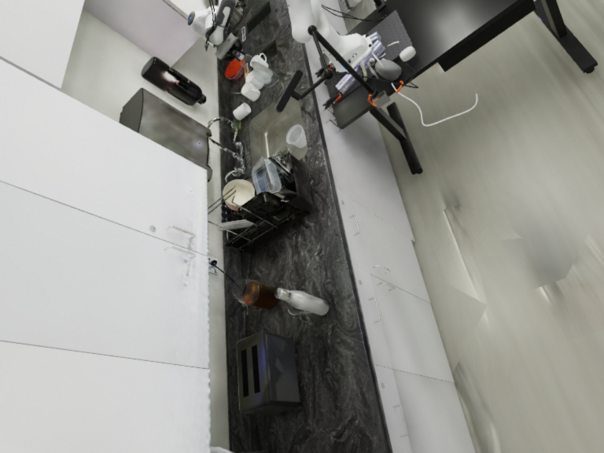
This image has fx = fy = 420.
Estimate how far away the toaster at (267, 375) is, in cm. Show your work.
Physical size ≈ 30.3 cm
Edges: (265, 332), (270, 414)
Size in the image = sqrt((270 - 265)^2 + (414 - 332)^2) = 82 px
Depth = focal length * physical size / size in the image = 420 * 30.3 / 82 = 155.2 cm
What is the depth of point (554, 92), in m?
2.251
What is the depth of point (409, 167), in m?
2.707
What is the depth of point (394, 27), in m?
2.125
